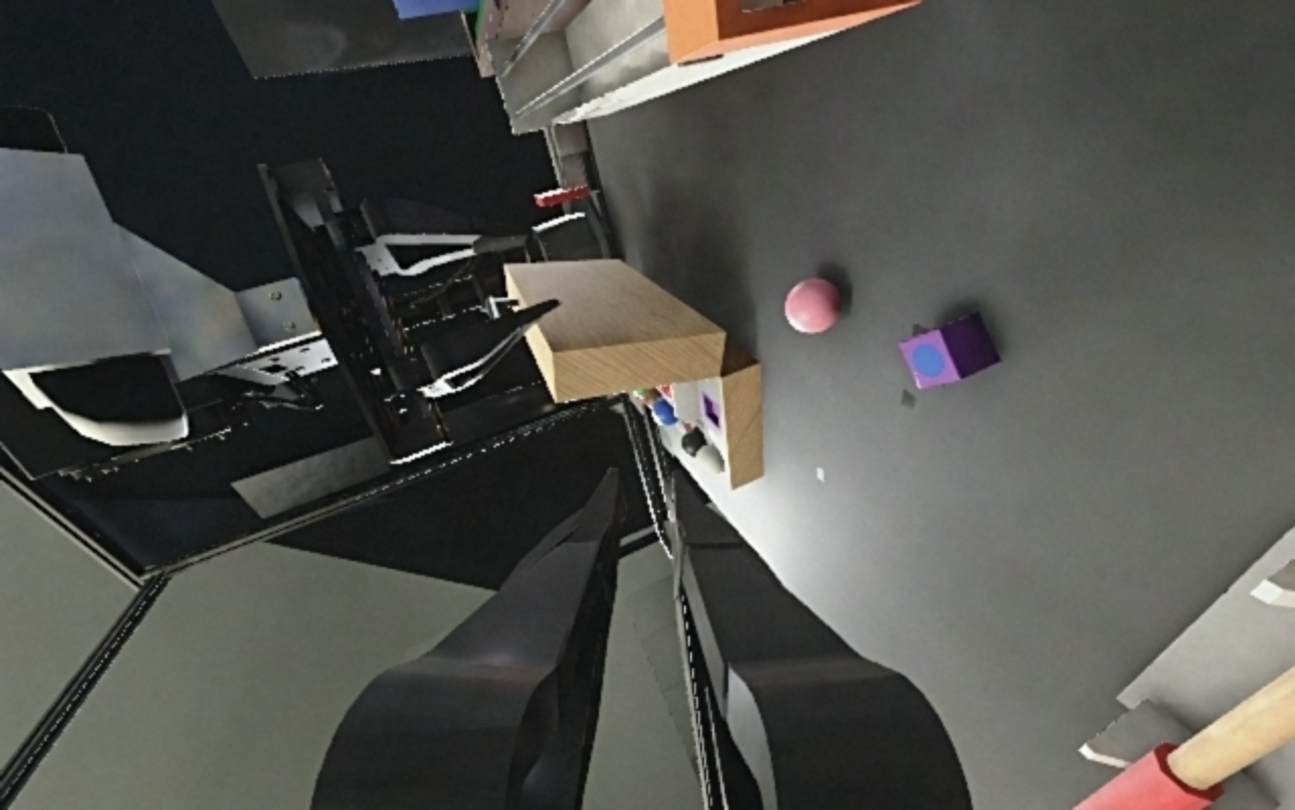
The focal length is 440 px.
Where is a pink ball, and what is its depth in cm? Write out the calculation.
Position in the image: (820, 298)
Endpoints: (785, 305), (841, 305)
Span in pixels = 841 - 785 = 56 px
Actual span: about 2.9 cm
Depth = focal length * actual span / span in pixels = 440 * 2.9 / 56 = 22.8 cm
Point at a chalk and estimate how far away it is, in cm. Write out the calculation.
Position in the image: (945, 353)
Endpoints: (939, 327), (960, 378)
Span in pixels = sqrt((960 - 939)^2 + (378 - 327)^2) = 55 px
Actual span: about 2.2 cm
Depth = focal length * actual span / span in pixels = 440 * 2.2 / 55 = 17.6 cm
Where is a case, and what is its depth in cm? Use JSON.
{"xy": [618, 333], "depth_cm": 31.8}
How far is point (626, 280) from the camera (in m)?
0.44
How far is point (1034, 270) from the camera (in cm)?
15.7
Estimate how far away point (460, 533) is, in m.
0.96
